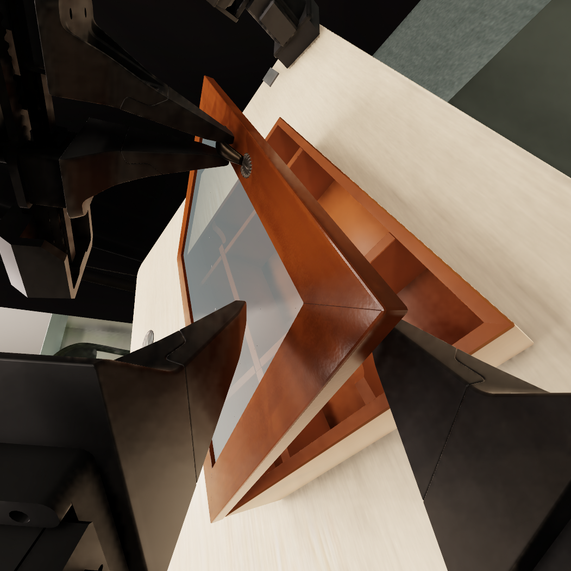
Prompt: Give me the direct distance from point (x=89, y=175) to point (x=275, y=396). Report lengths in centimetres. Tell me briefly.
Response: Measured in 3D, the distance from point (x=89, y=175) to point (x=275, y=396) is 12.0 cm.

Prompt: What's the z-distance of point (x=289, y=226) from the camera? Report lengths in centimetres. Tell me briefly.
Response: Point (x=289, y=226) sits 9.5 cm from the camera.

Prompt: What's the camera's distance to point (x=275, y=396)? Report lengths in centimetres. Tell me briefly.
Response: Point (x=275, y=396) appears at a camera distance of 10.1 cm.

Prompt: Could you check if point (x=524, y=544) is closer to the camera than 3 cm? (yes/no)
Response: No

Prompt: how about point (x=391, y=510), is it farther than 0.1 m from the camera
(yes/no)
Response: Yes

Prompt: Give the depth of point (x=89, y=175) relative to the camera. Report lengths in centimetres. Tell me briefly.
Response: The distance between the lens and point (x=89, y=175) is 11.8 cm.

